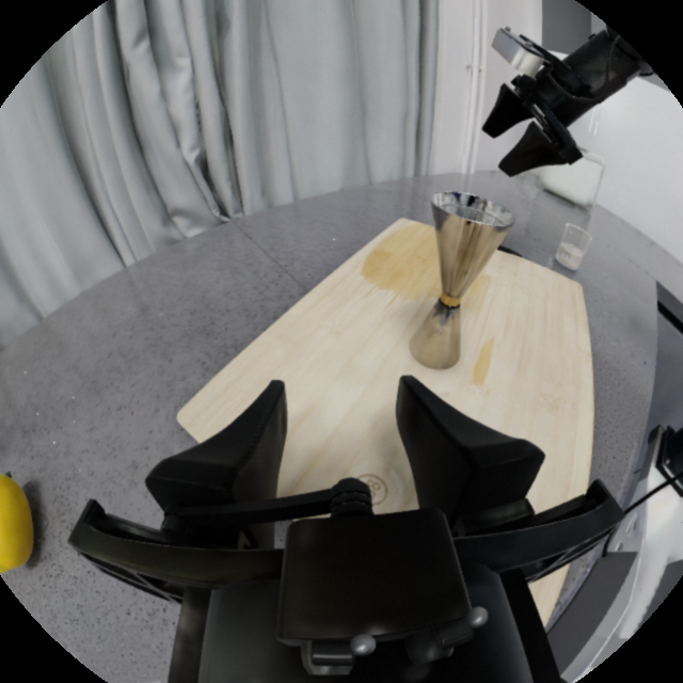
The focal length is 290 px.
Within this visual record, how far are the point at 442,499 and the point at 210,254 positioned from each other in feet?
1.325

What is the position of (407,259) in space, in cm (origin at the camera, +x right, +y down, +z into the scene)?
(7.2, -8.9, 29.8)

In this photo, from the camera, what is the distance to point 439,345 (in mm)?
186

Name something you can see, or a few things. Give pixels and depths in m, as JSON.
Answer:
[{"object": "silver metal jigger", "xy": [439, 345], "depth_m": 0.186}, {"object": "clear beaker", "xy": [580, 243], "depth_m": 0.299}]

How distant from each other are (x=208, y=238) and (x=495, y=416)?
1.483ft

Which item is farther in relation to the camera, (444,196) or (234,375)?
(234,375)

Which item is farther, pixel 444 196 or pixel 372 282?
pixel 372 282

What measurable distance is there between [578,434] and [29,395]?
56.4 cm

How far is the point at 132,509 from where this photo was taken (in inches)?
5.47

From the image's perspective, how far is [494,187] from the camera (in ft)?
2.018

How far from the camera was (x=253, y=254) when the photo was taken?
35.5 centimetres

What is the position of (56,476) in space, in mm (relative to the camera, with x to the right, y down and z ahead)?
(-255, 121, 141)

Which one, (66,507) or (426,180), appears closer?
(66,507)

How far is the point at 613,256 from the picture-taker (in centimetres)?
39.2

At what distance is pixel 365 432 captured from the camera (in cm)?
16.7

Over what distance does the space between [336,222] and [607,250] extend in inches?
23.41

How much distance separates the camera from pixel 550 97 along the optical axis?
0.143 meters

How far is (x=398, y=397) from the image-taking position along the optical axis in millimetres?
123
